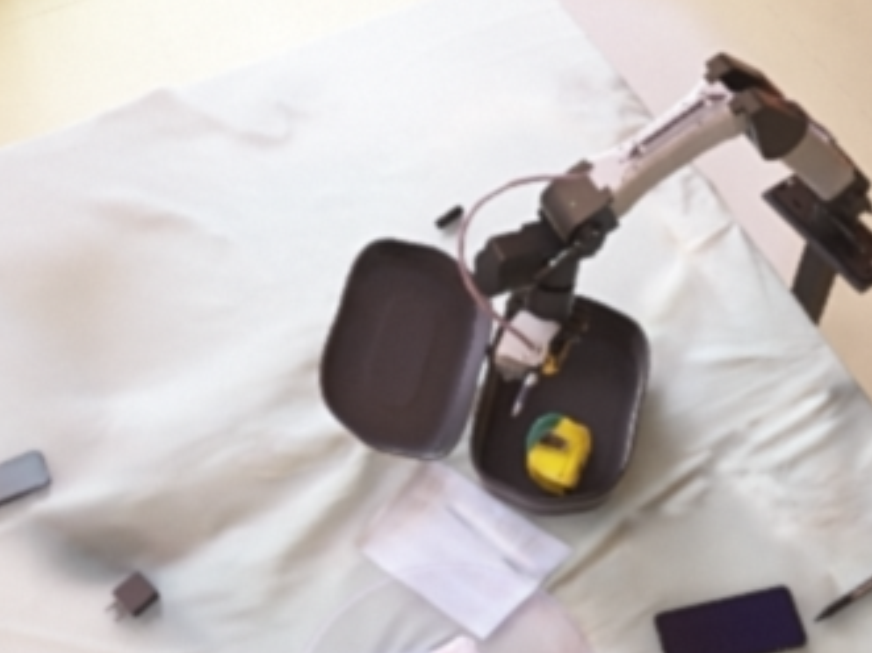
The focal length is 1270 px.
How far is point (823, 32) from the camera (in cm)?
271.4
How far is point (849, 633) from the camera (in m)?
1.502
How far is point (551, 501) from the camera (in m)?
1.509
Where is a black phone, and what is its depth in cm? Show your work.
Position in the image: (746, 641)
Edge pixels: (661, 646), (798, 614)
Size in the image = sqrt((798 - 661)**2 + (646 - 614)**2) = 141 px
True size ~ 16.8 cm
Distance from the camera = focal length * true size / size in the image = 1270 * 16.8 / 141 = 151.3 cm
